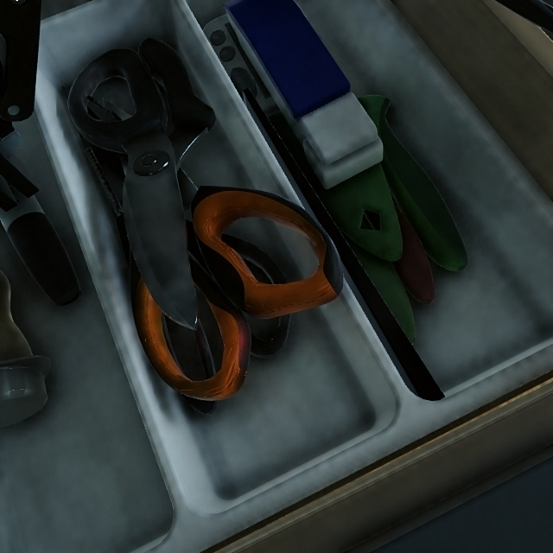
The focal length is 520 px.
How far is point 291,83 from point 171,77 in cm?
7.5

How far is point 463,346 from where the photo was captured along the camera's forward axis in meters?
0.246

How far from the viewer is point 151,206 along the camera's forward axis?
0.229m

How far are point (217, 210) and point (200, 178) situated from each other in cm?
6.7

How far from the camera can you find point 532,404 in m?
0.152

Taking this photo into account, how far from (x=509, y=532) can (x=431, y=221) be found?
16.5cm

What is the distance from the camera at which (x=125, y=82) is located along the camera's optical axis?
1.060 ft

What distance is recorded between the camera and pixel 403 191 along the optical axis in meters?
0.268

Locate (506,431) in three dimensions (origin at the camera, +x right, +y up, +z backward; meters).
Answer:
(0.067, -0.045, -0.150)

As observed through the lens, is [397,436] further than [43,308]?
No

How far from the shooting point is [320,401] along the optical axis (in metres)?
0.241

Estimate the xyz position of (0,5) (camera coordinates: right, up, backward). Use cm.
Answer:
(-9.7, 9.5, -18.2)

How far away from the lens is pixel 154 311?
0.234m

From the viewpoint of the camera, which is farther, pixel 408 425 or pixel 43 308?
pixel 43 308

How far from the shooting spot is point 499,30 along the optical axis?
20.9 cm

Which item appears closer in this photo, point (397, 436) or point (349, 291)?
point (397, 436)

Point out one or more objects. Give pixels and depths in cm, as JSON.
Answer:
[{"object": "black handled shears", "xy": [178, 301], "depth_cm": 19.6}, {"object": "orange handled scissors", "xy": [259, 299], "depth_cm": 20.5}]
